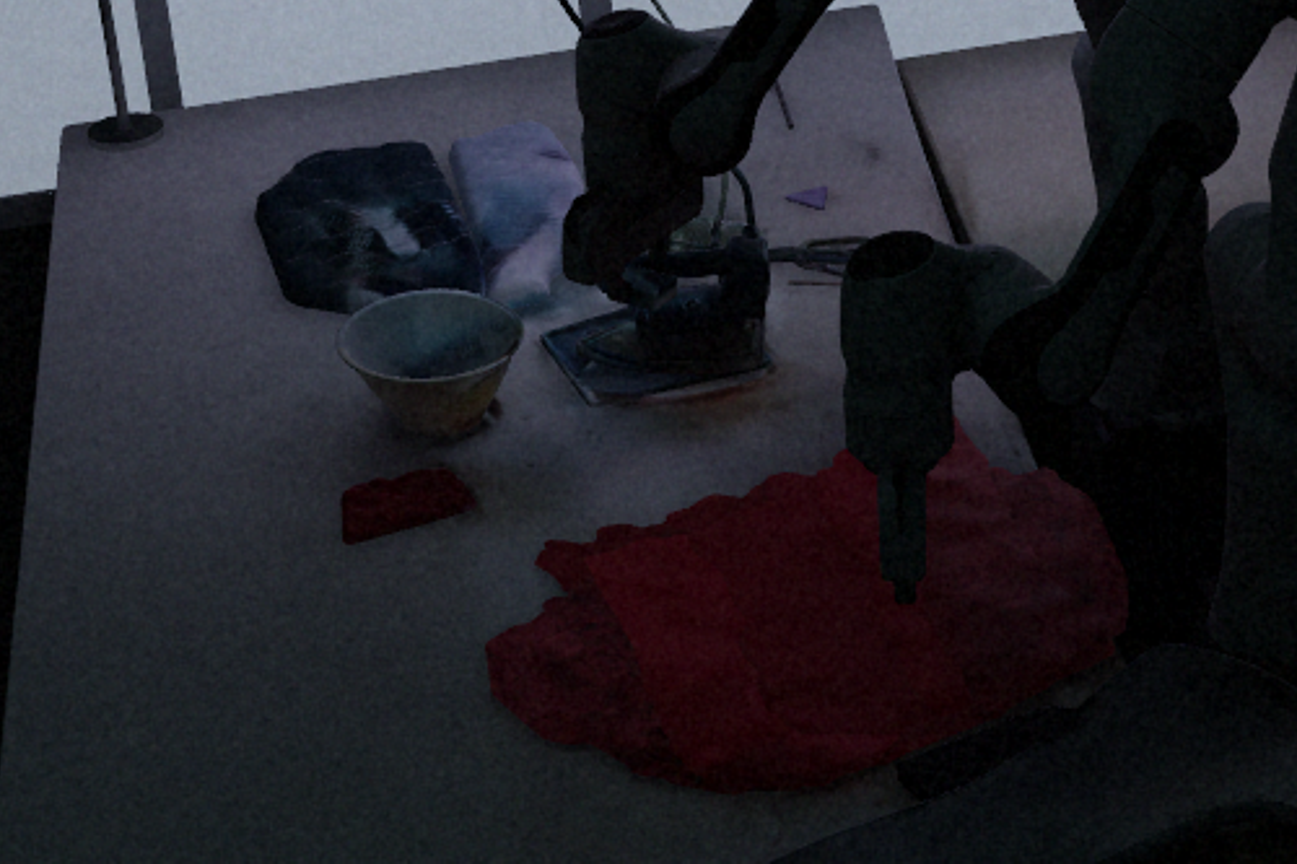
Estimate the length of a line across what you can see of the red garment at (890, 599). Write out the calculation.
Real size ≈ 61.9 cm
Edge pixels: (513, 715), (1107, 533)
Size in pixels = sqrt((1107 - 513)^2 + (715 - 533)^2) = 621 px
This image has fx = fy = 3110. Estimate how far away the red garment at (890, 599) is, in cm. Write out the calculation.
Distance from the camera = focal length * real size / size in pixels = 3110 * 61.9 / 621 = 310.0 cm
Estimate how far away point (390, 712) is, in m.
2.857
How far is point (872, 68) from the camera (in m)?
4.095
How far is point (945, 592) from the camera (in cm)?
293.8
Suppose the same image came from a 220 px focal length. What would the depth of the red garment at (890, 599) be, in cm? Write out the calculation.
Distance from the camera = focal length * real size / size in pixels = 220 * 61.9 / 621 = 21.9 cm
